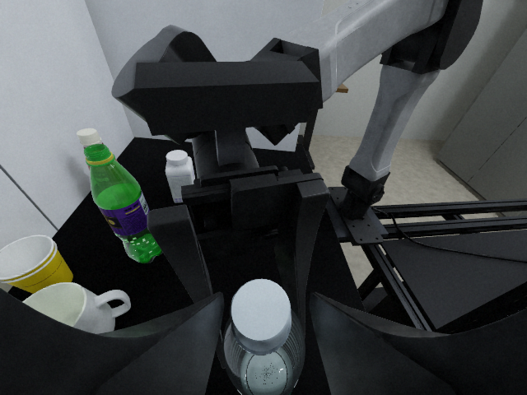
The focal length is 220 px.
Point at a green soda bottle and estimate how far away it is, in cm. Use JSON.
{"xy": [130, 202], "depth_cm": 31.7}
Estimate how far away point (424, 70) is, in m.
0.286
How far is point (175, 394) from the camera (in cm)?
6.1
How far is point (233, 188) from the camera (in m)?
0.127
